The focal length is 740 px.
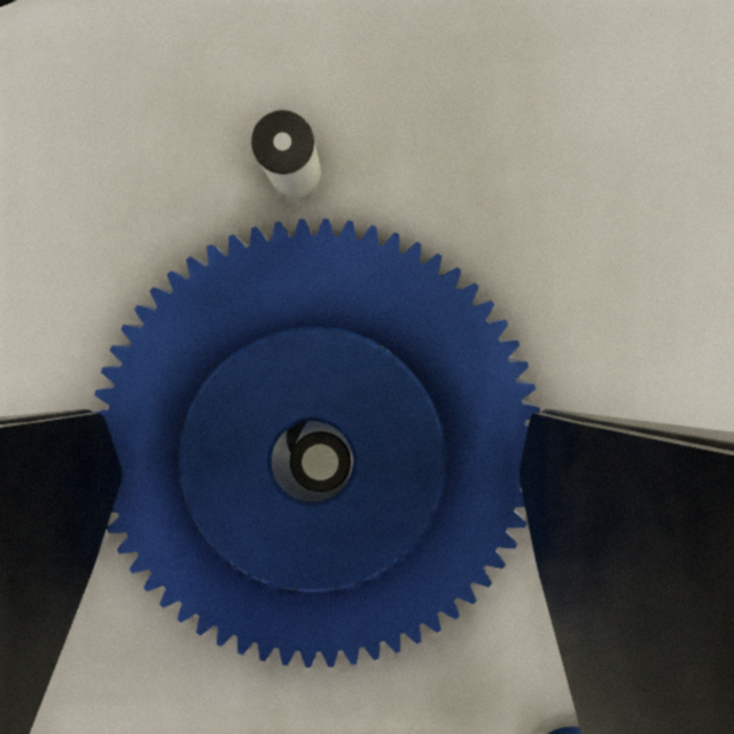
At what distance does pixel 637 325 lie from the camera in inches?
4.40

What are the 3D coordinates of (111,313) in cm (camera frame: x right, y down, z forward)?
(-3.8, -0.8, 11.1)

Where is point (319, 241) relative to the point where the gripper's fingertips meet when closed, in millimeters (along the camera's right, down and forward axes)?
(-1, -26, 8)

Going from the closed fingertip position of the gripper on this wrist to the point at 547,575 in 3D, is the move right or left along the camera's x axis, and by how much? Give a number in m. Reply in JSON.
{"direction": "right", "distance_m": 0.026}

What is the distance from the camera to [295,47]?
108 mm

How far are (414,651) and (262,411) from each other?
0.161 feet

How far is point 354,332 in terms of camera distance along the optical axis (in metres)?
0.10

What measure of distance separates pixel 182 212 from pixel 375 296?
3.2 cm

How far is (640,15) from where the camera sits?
0.11 metres

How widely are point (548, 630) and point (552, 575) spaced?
0.133ft

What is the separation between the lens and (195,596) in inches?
4.08

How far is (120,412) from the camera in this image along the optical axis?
0.334 ft

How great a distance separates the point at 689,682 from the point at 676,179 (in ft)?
0.27

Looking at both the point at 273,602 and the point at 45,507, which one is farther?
the point at 273,602

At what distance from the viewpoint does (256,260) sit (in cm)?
10.1

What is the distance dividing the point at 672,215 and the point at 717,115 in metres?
0.02

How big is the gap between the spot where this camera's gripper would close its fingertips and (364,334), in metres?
0.02

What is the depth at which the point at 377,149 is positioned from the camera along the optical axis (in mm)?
110

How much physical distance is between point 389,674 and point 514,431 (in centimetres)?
4.4

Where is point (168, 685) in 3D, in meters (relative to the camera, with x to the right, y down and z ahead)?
(-0.031, 0.049, 0.114)

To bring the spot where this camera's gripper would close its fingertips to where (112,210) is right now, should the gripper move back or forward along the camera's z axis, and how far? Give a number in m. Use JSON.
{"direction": "forward", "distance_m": 0.018}

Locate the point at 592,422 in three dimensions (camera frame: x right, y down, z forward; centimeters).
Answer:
(2.1, 0.5, 6.8)

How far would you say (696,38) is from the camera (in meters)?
0.11

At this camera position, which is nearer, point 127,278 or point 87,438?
point 87,438
